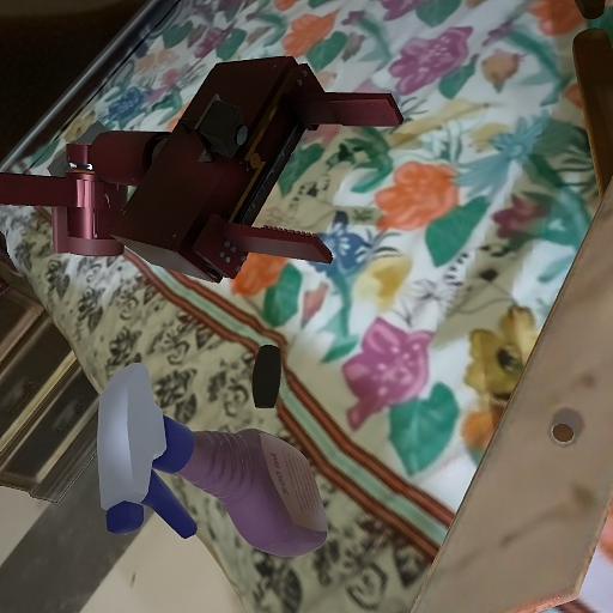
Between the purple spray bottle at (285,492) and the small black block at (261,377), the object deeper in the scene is the small black block.
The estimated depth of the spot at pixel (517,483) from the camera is 16 cm.
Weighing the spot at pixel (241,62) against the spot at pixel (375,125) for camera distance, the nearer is the spot at pixel (375,125).
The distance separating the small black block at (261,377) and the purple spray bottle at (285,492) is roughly 16 cm.
